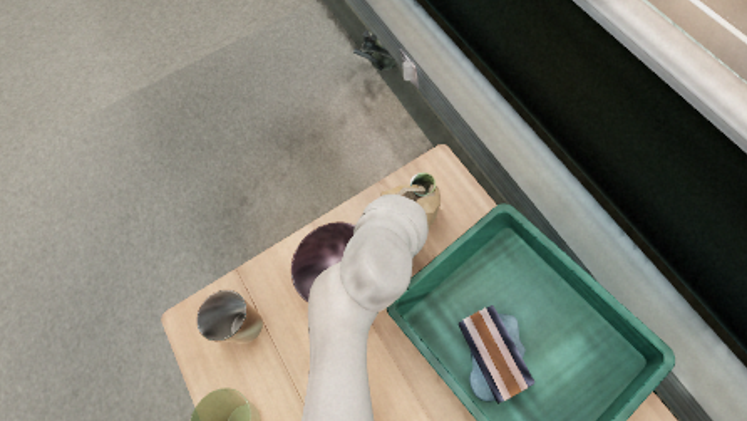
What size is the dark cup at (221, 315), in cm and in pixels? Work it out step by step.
Actual size ≈ 10.0 cm
Opposite edges: (197, 314), (262, 318)
Apparent size = √((262 − 197)² + (318 − 314)²) = 65 px
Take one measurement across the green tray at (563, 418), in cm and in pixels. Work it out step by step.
Actual size ≈ 26.3 cm
Opposite edges: (465, 406), (593, 278)
Apparent size = √((593 − 465)² + (406 − 278)²) = 181 px
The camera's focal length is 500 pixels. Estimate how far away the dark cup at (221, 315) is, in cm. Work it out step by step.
Distance from the camera = focal length × actual size ÷ apparent size = 500 × 10.0 ÷ 65 = 76.9 cm
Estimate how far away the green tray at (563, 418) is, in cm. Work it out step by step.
Distance from the camera = focal length × actual size ÷ apparent size = 500 × 26.3 ÷ 181 = 72.7 cm
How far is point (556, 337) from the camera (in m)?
0.793
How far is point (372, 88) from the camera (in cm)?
160.8
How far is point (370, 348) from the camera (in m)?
0.810
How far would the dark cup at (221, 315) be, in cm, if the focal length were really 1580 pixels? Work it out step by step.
Distance from the camera = focal length × actual size ÷ apparent size = 1580 × 10.0 ÷ 65 = 243.1 cm
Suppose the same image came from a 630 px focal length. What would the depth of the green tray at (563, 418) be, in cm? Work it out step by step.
Distance from the camera = focal length × actual size ÷ apparent size = 630 × 26.3 ÷ 181 = 91.5 cm
